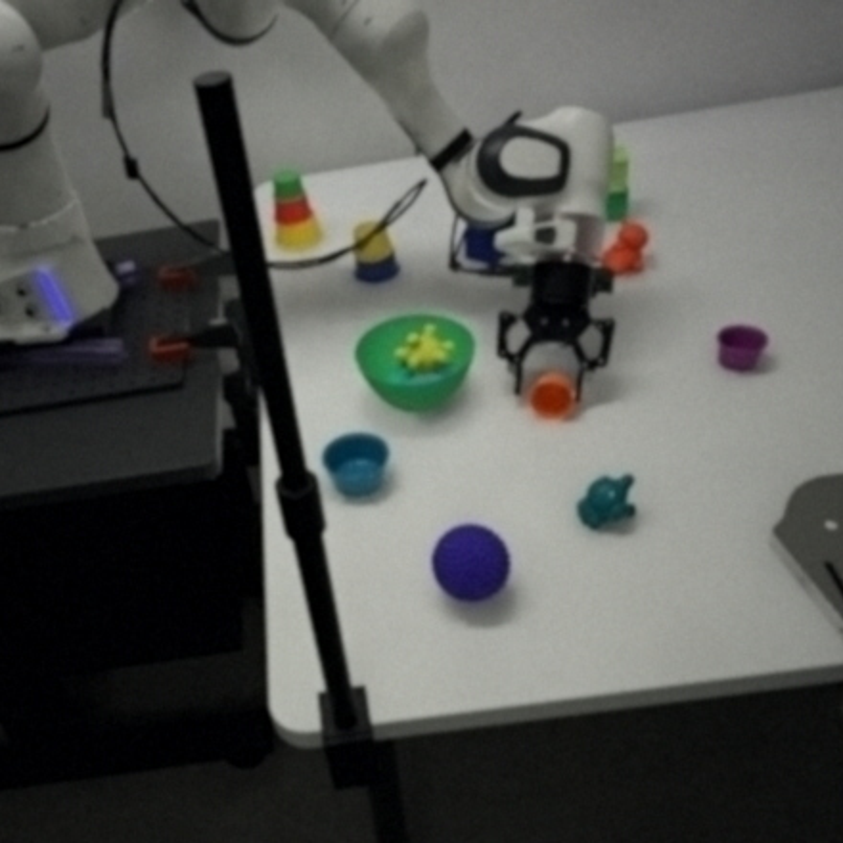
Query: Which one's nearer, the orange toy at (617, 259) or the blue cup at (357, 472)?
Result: It's the blue cup.
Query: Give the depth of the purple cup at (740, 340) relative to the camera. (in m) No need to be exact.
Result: It's 1.17 m away.
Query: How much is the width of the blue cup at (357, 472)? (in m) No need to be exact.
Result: My estimate is 0.08 m.
